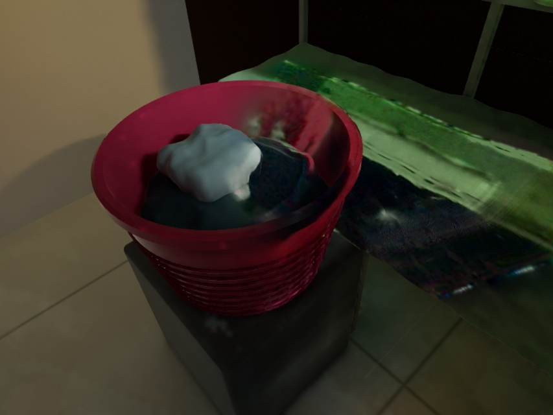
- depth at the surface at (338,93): 66 centimetres
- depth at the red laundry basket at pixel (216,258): 40 centimetres
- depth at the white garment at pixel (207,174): 45 centimetres
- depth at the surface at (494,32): 57 centimetres
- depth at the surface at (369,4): 70 centimetres
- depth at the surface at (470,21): 60 centimetres
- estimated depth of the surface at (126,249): 64 centimetres
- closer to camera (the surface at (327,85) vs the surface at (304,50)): the surface at (327,85)
